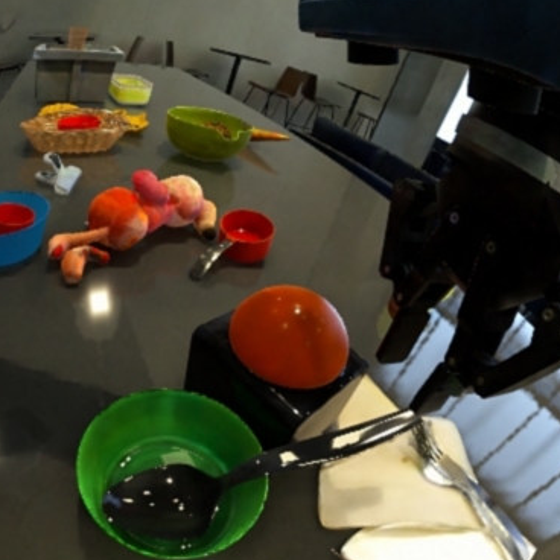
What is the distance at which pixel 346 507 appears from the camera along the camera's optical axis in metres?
0.260

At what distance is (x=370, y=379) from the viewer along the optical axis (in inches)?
15.40

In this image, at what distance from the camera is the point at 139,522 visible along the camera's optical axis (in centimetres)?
20.0

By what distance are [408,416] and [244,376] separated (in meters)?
0.121

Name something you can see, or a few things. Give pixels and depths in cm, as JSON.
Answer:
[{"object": "black utensil", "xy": [195, 499], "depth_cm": 23.2}, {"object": "grey bin", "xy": [73, 72], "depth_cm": 94.0}, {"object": "metal fork", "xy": [448, 469], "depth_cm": 31.2}, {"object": "green bowl", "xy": [194, 139], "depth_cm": 72.5}]

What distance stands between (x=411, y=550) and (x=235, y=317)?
224 mm

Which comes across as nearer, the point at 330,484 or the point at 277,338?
the point at 277,338

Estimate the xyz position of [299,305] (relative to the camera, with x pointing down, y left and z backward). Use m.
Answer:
(0.016, -0.012, -0.254)

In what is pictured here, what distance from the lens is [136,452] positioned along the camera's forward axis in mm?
252

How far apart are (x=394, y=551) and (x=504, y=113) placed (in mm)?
290

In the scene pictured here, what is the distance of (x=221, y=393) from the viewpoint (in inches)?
10.61

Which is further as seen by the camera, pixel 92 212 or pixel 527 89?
pixel 92 212

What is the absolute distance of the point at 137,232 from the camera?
42.4cm

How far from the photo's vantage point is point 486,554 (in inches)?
9.54

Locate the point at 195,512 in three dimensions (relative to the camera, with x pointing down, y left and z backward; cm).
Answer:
(15.2, 5.9, -22.4)

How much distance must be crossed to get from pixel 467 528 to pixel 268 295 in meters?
0.266

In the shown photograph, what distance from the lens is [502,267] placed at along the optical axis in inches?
5.74

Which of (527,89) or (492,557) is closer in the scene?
(527,89)
